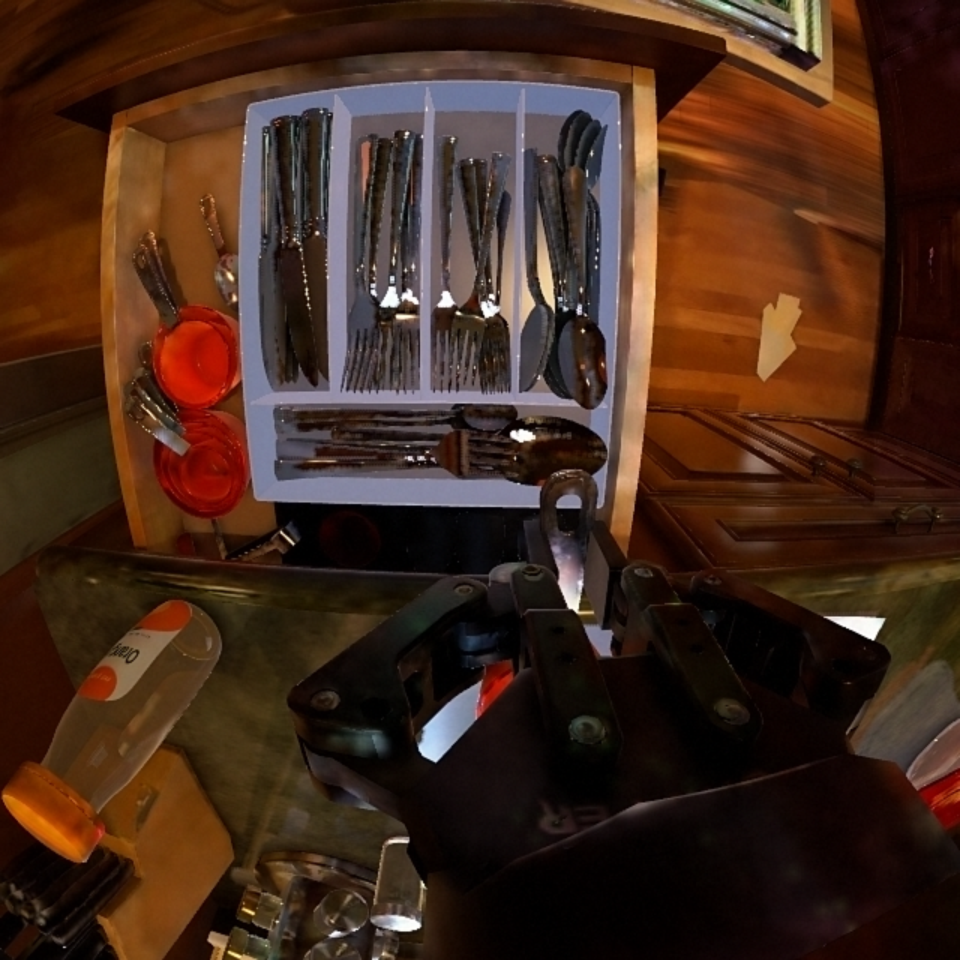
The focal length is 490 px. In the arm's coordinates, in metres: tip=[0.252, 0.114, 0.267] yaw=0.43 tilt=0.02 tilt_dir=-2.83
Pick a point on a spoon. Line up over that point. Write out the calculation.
Spoon: at (591, 315)
Where the gripper would land: (517, 423)
Gap right in the image ≈ 0.057 m
Gap up in the image ≈ 0.084 m
Image right, in the arm's axes = (cos(yaw), sin(yaw)) = (cos(0.43), sin(0.43)) = (0.909, 0.417)
Image up, in the arm's axes = (-sin(yaw), cos(yaw)) = (-0.417, 0.909)
Move = gap right · image right + gap up · image up = 0.057 · (0.909, 0.417) + 0.084 · (-0.417, 0.909) = (0.017, 0.100) m
Target = tip + move = (0.252, 0.114) + (0.017, 0.100) = (0.269, 0.214) m
Distance to move = √(0.017² + 0.100²) = 0.101 m
Lined up before the move (within 0.02 m)? 0.101 ≥ 0.02, so no
